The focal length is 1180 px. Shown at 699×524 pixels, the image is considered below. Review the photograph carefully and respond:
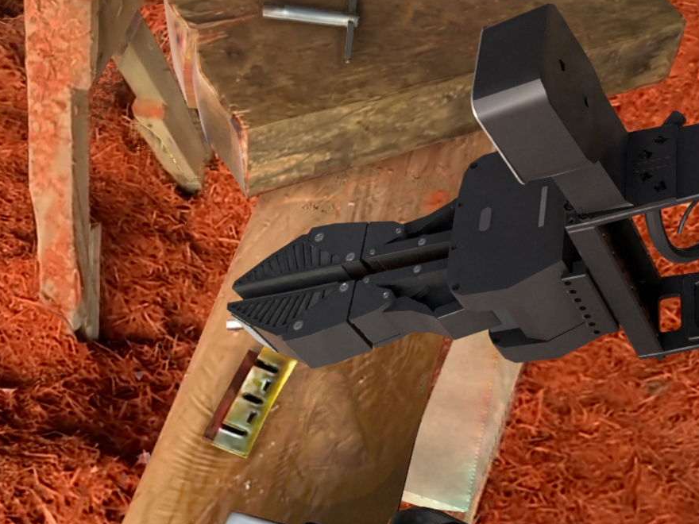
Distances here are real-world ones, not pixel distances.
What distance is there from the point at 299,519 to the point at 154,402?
31.67 inches

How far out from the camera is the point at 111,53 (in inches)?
53.59

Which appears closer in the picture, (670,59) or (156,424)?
(670,59)

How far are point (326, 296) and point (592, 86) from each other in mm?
176

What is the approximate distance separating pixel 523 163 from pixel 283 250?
7.69 inches

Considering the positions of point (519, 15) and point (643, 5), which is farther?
point (643, 5)

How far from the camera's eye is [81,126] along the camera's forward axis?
1354 mm

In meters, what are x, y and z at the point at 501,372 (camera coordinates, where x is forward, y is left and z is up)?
(1.656, -0.214, -0.156)

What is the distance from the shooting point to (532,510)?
1518 mm

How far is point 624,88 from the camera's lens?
0.984m

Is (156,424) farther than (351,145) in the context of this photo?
Yes

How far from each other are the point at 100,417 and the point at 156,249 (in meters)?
0.331

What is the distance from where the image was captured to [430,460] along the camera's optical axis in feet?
5.123

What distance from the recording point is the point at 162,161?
174.3cm

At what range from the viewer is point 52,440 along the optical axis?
1.323 m

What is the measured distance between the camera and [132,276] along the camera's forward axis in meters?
1.643

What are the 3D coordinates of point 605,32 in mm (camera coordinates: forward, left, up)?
(937, -205, 184)
